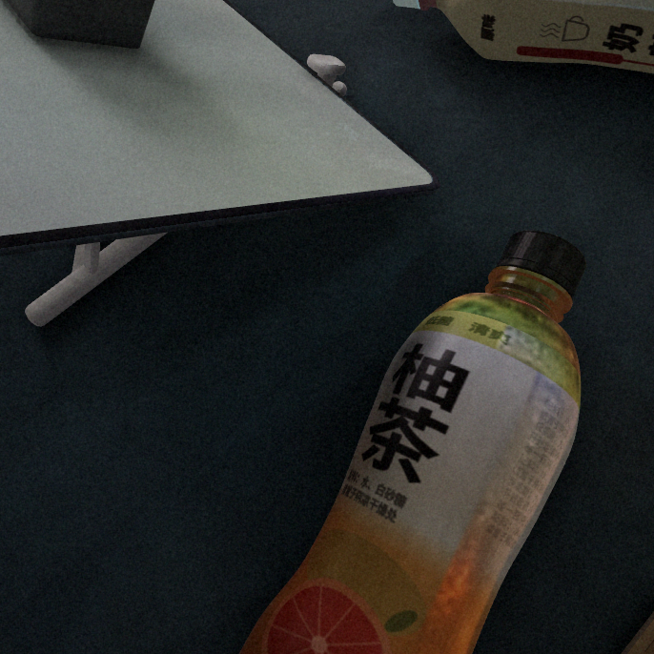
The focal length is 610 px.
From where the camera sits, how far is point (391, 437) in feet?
0.668

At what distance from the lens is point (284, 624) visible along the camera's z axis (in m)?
0.190

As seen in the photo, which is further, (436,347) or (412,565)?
(436,347)

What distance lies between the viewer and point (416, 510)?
0.191 metres

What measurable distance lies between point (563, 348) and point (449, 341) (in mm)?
38

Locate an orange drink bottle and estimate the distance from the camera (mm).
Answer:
(426, 476), 193 mm

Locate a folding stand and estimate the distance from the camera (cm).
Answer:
(113, 255), 30.2 cm

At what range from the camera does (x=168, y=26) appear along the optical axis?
0.902 feet

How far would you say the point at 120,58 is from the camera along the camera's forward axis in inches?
9.08

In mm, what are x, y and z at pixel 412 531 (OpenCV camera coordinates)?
(25, 60, 190)

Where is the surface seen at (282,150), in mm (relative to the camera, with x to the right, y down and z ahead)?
(-17, -69, 230)

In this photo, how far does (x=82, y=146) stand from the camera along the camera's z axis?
0.178 meters

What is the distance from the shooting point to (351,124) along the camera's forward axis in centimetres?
27.7

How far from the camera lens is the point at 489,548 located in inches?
7.54

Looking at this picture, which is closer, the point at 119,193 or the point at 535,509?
the point at 119,193

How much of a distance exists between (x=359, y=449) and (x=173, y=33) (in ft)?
0.674

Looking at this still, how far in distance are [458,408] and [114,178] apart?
12.6cm

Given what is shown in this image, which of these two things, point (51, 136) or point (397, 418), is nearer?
point (51, 136)
